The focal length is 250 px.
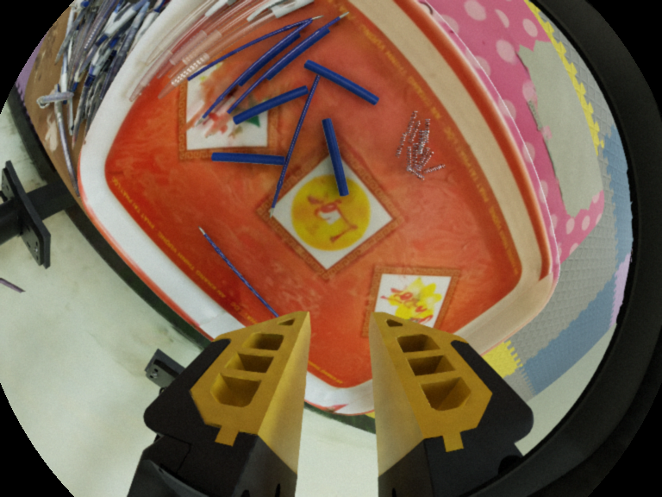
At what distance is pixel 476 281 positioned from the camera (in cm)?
20.5

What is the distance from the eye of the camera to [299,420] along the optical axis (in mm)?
72

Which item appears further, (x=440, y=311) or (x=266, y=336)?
(x=440, y=311)

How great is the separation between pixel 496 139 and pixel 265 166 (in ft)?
0.556

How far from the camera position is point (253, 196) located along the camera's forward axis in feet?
0.572

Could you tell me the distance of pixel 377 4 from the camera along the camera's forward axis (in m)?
0.106

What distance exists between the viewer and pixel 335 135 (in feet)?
0.510

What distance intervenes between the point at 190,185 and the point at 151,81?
0.100m

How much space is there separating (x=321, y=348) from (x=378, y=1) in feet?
1.003

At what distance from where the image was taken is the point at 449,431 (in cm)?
3.2

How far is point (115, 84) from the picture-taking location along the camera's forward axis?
0.353ft

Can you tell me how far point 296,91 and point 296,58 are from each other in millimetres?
28

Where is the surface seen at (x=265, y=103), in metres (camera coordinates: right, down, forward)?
(-0.044, -0.096, 0.140)

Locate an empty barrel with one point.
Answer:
[215,48]

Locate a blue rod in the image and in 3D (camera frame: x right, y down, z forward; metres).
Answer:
(341, 191), at (0.007, -0.039, 0.166)

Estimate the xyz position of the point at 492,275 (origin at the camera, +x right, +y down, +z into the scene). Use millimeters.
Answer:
(157, 26, 202)

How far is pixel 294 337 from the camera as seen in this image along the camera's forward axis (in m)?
0.071

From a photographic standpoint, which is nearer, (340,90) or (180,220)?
(340,90)

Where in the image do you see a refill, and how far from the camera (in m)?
(229, 89), 0.132 m

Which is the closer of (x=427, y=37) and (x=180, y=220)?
(x=427, y=37)
